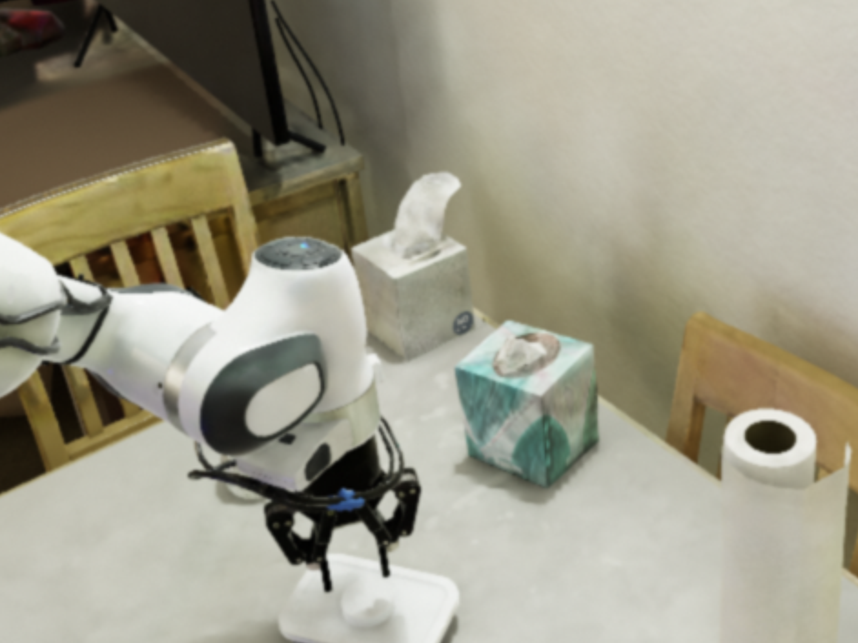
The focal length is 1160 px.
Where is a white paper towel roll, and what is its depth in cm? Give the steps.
Location: (766, 483)
Opposite edges: (721, 570), (841, 572)
Size in the image = √((841 − 721)² + (572 − 570)²) = 120 px
Real size ≈ 9.5 cm
Depth = focal length × real size / size in the image = 1160 × 9.5 / 120 = 91.8 cm
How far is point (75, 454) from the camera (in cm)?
176.6
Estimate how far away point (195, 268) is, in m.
2.087
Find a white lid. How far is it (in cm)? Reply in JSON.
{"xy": [416, 623], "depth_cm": 109.0}
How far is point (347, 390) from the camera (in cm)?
94.6
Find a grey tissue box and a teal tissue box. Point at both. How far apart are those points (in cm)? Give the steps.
Grey tissue box: at (396, 266), depth ≈ 147.3 cm
Teal tissue box: at (532, 390), depth ≈ 122.6 cm
Difference in the image plane ≈ 20.9 cm
Depth difference = 147.3 − 122.6 = 24.7 cm
Straight-line distance = √(difference in the image plane² + depth difference²) = √(20.9² + 24.7²) = 32.4 cm
